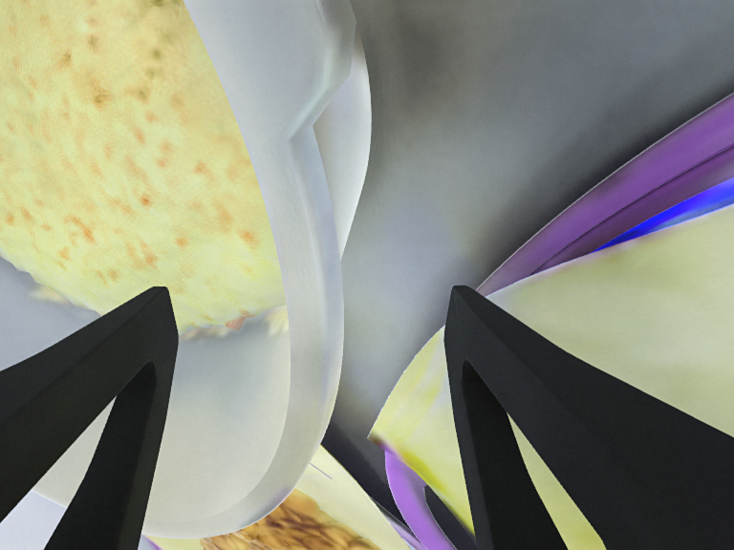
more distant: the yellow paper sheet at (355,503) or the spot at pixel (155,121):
The yellow paper sheet at (355,503)
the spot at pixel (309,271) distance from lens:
90 mm
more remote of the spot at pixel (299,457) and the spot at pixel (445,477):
The spot at pixel (445,477)
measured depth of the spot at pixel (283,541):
375 mm
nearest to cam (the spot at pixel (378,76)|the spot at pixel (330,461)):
The spot at pixel (378,76)
